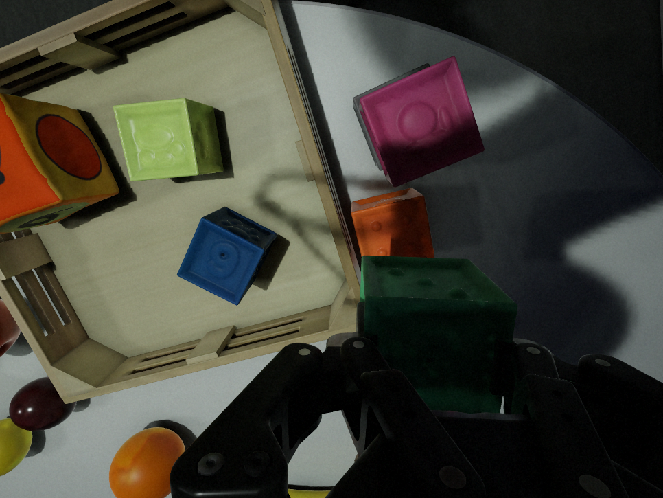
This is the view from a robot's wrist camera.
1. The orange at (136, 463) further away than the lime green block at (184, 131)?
yes
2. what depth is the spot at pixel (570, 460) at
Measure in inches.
roughly 2.7in
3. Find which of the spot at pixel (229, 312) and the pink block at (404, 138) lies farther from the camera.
the spot at pixel (229, 312)
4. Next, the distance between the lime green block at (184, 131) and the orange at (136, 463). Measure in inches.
roughly 12.5in
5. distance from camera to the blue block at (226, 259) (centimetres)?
roughly 27.4cm
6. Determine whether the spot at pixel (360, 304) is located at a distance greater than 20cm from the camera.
no
